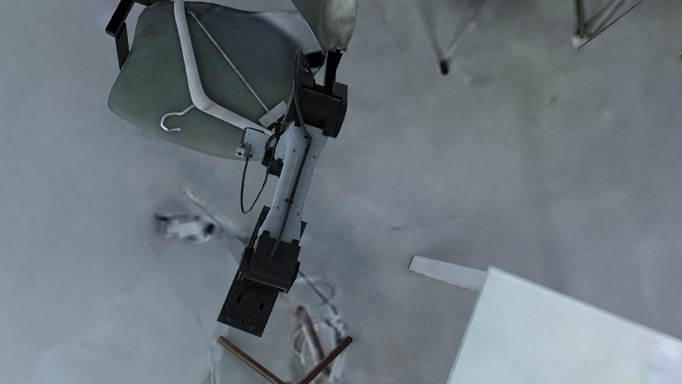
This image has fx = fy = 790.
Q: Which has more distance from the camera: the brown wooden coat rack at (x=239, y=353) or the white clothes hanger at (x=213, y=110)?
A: the brown wooden coat rack
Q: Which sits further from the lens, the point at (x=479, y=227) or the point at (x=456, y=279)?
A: the point at (x=479, y=227)
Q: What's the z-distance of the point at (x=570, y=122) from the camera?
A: 2.52 meters
